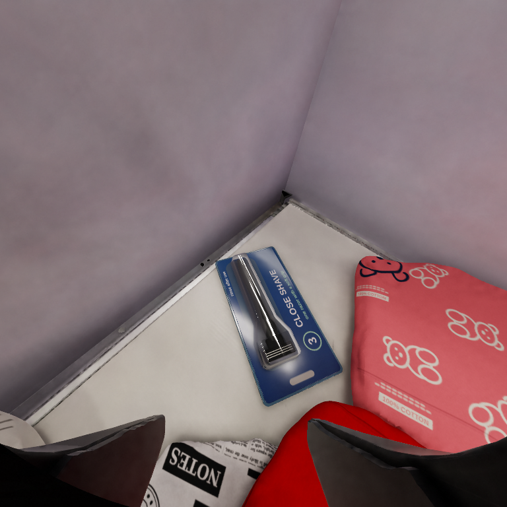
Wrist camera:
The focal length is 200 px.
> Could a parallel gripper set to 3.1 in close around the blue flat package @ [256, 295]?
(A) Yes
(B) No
B
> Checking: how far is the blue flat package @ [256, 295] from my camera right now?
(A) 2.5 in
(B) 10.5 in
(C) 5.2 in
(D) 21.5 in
B
